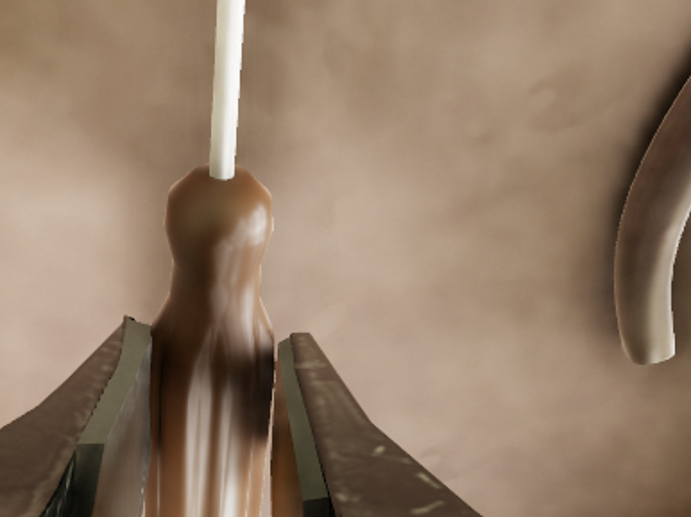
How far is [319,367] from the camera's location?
0.13 metres

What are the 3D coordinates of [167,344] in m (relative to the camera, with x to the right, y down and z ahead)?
(-0.024, 0.011, 0.134)

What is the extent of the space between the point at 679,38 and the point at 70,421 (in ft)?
0.36

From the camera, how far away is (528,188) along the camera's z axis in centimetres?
17.3

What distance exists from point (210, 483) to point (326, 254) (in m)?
0.05

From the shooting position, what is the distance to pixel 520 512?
0.21 metres

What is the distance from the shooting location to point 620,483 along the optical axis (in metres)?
0.21

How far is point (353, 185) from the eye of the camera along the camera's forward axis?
170 mm

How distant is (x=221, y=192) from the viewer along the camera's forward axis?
124mm

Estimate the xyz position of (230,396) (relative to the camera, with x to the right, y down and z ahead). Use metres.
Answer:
(-0.015, 0.018, 0.134)

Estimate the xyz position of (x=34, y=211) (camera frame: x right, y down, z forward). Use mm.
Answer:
(-52, -8, 167)

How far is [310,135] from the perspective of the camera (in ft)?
0.54

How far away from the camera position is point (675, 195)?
0.17m

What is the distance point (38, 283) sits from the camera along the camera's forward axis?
0.17 meters
